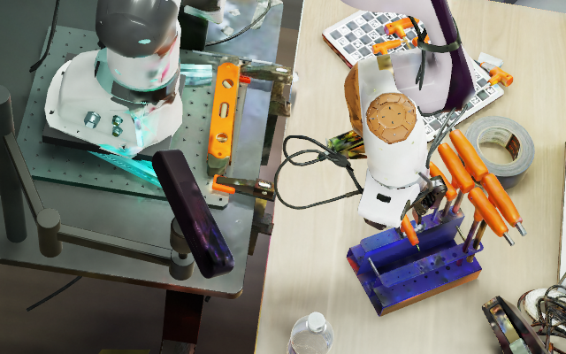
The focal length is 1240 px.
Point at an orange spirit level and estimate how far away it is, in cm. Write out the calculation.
Position in the image: (227, 78)
Endpoints: (212, 115), (235, 117)
Apparent size = √((235 - 212)² + (117 - 115)²) = 23 px
Actual size ≈ 3.8 cm
Distance = focal length × actual size / apparent size = 1240 × 3.8 / 23 = 204.9 cm
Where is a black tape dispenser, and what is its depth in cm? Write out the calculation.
Position in the image: (508, 335)
Endpoints: (498, 342), (527, 321)
Apparent size = √((527 - 498)² + (342 - 321)²) = 36 px
Actual size ≈ 6.0 cm
Distance = focal length × actual size / apparent size = 1240 × 6.0 / 36 = 206.7 cm
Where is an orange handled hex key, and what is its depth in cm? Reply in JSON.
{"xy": [487, 67], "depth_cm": 231.9}
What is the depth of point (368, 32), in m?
2.340
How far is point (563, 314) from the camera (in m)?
2.073
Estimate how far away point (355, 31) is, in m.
2.337
